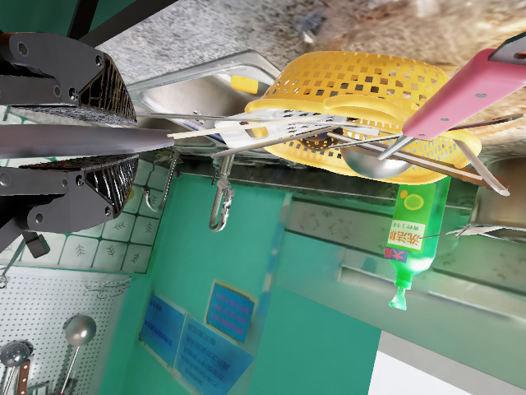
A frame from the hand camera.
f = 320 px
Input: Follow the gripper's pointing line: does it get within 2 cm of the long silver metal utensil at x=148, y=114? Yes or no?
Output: no
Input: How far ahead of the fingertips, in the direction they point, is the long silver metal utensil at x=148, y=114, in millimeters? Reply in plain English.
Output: To be level with the long silver metal utensil at x=148, y=114, the gripper must still advance 83 mm.
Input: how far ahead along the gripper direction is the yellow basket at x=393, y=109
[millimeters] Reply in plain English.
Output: The approach depth from the fingertips to the yellow basket at x=393, y=109 is about 67 mm.
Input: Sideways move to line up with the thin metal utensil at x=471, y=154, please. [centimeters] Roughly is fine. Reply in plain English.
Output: The side offset from the fingertips to the thin metal utensil at x=471, y=154 works out to 23 cm to the right.
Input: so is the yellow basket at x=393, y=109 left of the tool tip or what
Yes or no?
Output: no
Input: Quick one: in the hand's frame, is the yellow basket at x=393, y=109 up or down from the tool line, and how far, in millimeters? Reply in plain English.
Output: The TCP, moving up or down in the gripper frame to center on the yellow basket at x=393, y=109, needs to go 23 mm up.
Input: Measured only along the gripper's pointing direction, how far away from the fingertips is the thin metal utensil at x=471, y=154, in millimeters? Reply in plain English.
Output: In the gripper's forward direction, the gap from the tips to the thin metal utensil at x=471, y=154 measures 65 mm.
